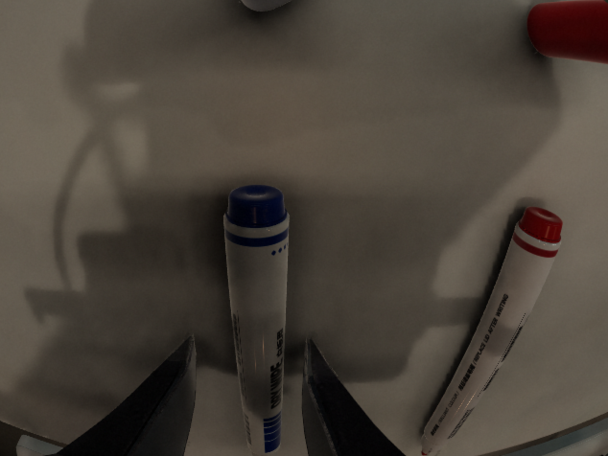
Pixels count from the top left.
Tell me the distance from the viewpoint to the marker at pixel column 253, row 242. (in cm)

7.4 centimeters

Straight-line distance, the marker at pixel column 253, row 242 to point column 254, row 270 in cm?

0.7 centimeters

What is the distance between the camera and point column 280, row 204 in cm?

7.6 centimeters

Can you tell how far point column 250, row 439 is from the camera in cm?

11.6 centimeters

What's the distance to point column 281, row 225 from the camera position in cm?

7.6 centimeters

